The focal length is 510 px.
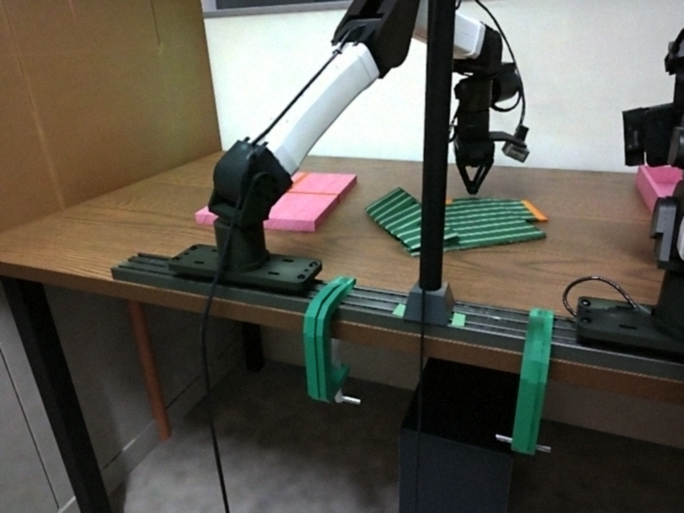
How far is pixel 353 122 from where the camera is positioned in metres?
1.343

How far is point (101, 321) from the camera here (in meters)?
1.203

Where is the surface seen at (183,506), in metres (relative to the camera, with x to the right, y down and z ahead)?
(-0.392, 0.616, 1.250)

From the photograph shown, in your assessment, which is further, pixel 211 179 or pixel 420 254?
pixel 211 179

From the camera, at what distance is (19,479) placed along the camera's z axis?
105.0 centimetres

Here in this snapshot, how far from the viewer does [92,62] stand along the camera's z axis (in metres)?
1.068

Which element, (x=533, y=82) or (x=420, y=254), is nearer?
(x=420, y=254)

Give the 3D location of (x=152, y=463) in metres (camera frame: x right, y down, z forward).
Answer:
(-0.515, 0.563, 1.379)

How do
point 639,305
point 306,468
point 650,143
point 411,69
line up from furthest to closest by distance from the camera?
1. point 306,468
2. point 411,69
3. point 650,143
4. point 639,305

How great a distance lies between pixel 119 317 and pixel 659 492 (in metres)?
1.392

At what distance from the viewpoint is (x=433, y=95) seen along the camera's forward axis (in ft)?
1.546

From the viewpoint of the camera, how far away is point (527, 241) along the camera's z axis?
80.4cm

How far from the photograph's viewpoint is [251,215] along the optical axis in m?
0.603

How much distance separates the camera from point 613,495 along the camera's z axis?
1.234 meters

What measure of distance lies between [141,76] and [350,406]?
108.1 centimetres

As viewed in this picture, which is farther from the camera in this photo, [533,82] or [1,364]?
[533,82]

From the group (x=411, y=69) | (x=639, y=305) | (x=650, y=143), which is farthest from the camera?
(x=411, y=69)

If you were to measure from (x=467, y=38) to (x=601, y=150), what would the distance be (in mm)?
541

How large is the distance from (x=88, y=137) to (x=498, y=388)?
0.986 meters

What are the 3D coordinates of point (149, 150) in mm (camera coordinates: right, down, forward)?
(-475, -260, 1248)

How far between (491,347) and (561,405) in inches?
41.96

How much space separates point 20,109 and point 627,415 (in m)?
1.605

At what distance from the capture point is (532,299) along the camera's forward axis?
2.082 ft
